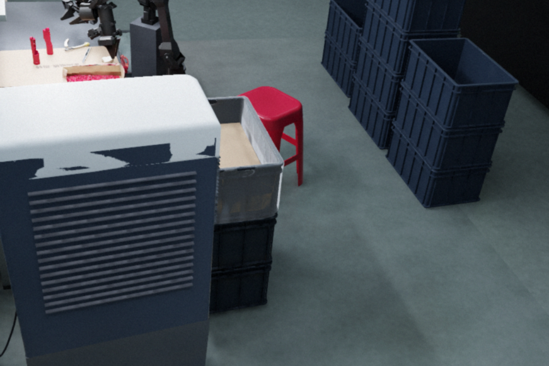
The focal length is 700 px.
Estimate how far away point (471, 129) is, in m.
3.59
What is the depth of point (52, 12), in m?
3.37
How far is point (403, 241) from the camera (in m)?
3.59
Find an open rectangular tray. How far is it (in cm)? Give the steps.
Position in the image: (85, 69)
Edge pixels: (61, 74), (124, 69)
Size in the image = sqrt((124 - 61)**2 + (74 - 69)**2) = 63 px
True size ~ 24.3 cm
Depth = focal length * true size / size in the image = 700 * 24.3 / 63 = 270.0 cm
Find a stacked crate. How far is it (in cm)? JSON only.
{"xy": [246, 278], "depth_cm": 296.0}
